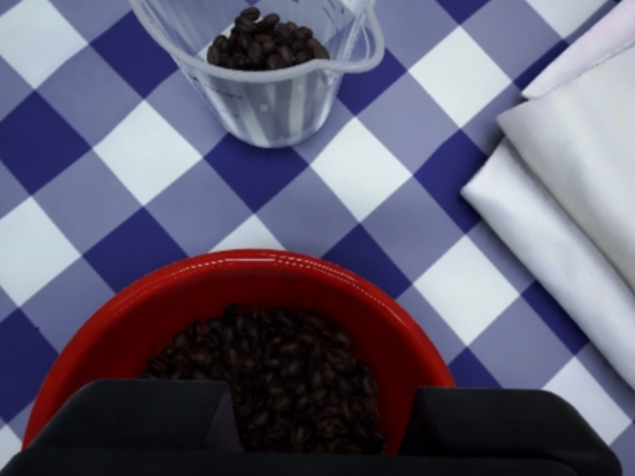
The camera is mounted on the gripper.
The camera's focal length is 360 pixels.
Please tell me the depth of the spot at pixel <3, 321> as seen from the camera.
[A] 18.2 cm [B] 32.8 cm [C] 106.7 cm [D] 59.2 cm
Answer: [A] 18.2 cm
Estimate the camera's range to the spot at pixel <487, 318>.
[A] 28.4 cm [B] 42.0 cm [C] 19.2 cm [D] 62.0 cm
Answer: [C] 19.2 cm
The spot at pixel <2, 244> — depth?
[A] 18.6 cm [B] 2.0 cm [C] 8.8 cm [D] 4.2 cm
Answer: [A] 18.6 cm
